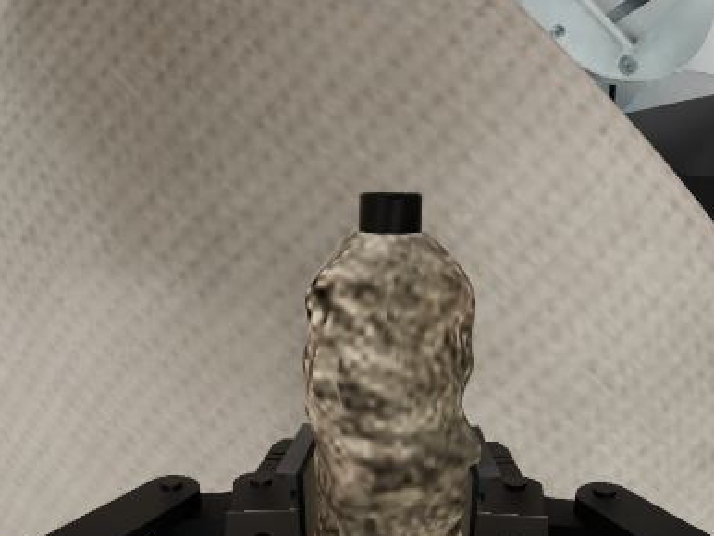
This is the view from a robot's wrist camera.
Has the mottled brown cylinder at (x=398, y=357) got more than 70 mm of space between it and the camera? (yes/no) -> Yes.
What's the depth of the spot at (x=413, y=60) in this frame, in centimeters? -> Around 20.7 cm.
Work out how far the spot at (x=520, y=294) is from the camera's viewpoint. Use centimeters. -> Around 22.1 cm.
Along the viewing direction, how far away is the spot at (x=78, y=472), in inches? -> Around 10.0 in.
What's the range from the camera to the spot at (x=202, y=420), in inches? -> Around 9.5 in.
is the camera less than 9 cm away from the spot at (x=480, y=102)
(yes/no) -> No.
